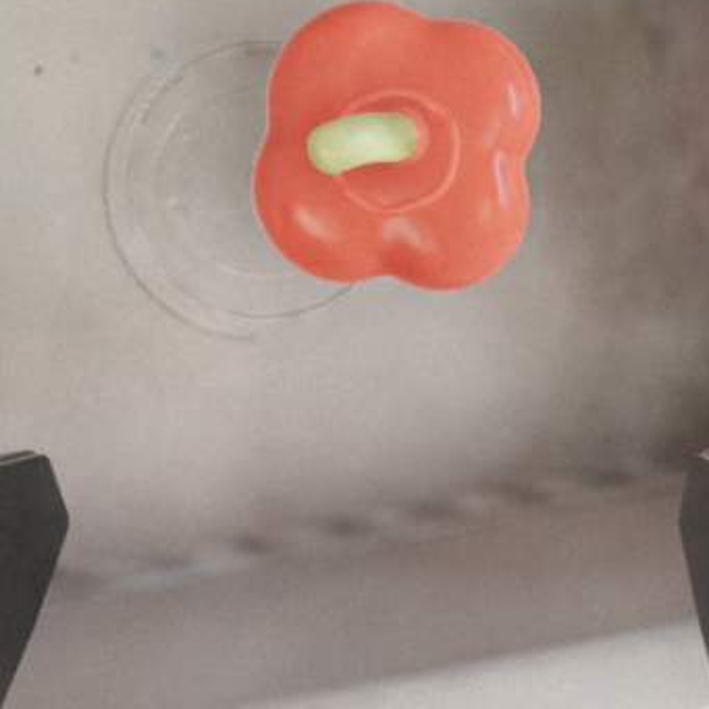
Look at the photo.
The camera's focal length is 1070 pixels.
| the red pepper breadth (centimetres) | 4.1 |
